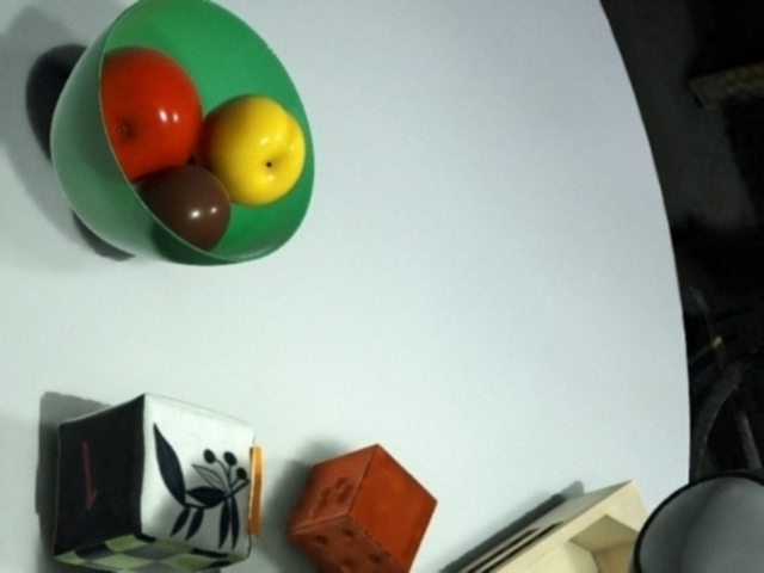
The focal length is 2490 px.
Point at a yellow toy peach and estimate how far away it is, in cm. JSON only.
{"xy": [241, 156], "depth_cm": 134.9}
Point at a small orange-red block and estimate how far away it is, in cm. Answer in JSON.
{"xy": [359, 518], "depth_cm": 138.6}
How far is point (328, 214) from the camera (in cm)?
151.6
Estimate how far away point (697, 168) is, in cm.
311.7
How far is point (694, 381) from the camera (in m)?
2.83
